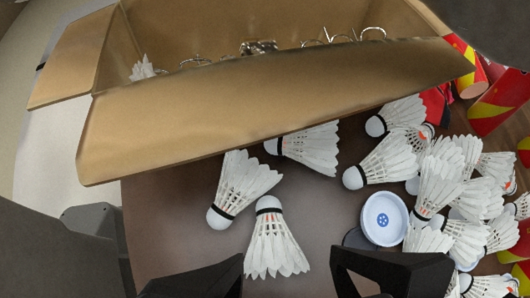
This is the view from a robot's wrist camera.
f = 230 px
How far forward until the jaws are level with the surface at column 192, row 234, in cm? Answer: about 8.0 centimeters
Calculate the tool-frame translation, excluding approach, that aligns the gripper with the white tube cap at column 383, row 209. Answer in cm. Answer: right: 11.2 centimeters, down: 1.0 centimeters
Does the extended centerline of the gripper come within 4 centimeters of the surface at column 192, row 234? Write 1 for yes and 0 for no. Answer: 0
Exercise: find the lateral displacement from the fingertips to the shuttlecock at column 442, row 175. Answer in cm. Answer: right: 17.7 centimeters
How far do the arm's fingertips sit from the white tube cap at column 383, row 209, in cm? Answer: about 14.7 centimeters
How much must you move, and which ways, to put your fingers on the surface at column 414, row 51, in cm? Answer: right: 11.5 centimeters, up: 14.1 centimeters, forward: 4.3 centimeters
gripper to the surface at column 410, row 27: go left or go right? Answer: right
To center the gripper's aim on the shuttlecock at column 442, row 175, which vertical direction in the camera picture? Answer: up
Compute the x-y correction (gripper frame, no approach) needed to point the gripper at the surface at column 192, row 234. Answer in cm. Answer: left: 8.2 centimeters, down: 2.6 centimeters
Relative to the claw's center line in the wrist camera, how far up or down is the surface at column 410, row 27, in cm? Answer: up: 19.9 centimeters
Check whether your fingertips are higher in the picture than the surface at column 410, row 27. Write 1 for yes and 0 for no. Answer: 0
